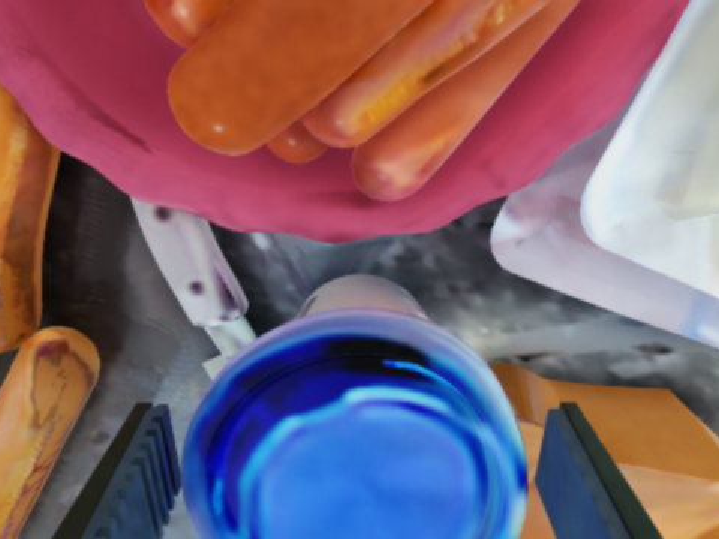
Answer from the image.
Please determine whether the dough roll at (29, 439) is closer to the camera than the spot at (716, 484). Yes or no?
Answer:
No.
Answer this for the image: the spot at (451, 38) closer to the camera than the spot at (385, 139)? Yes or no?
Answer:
Yes.
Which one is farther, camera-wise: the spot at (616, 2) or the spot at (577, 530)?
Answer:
The spot at (616, 2).
